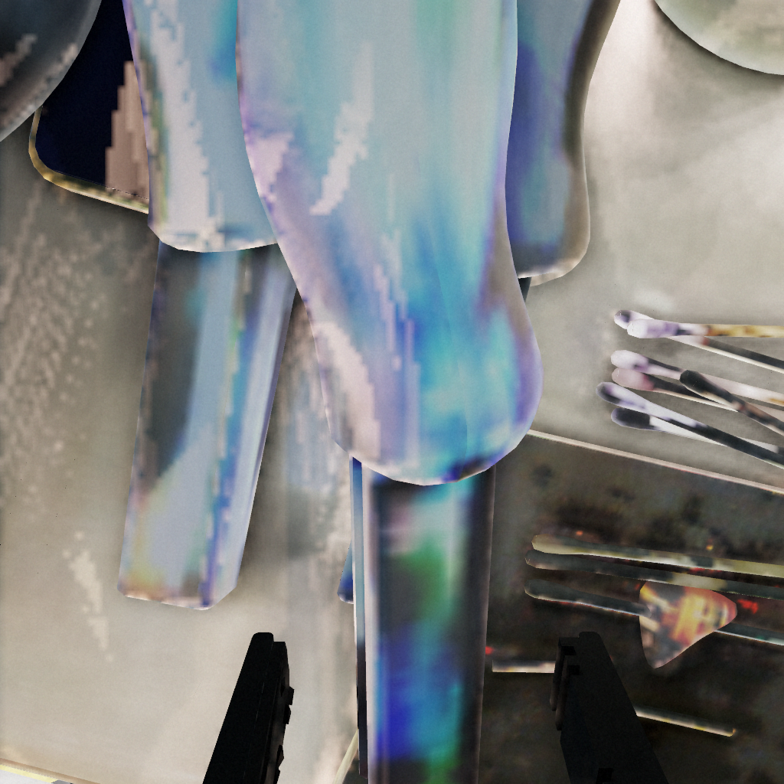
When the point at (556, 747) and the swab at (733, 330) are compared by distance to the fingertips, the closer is the point at (556, 747).
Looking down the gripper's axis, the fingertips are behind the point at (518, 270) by 1.2 inches.
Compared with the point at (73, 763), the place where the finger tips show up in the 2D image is higher.
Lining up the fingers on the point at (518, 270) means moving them 0.7 inches right and 2.6 inches up.
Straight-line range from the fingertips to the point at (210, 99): 4.1 inches.
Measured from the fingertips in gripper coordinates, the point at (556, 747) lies 1.3 inches right, 1.8 inches down and 0.7 inches forward.
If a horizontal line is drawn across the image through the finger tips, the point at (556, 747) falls below it.
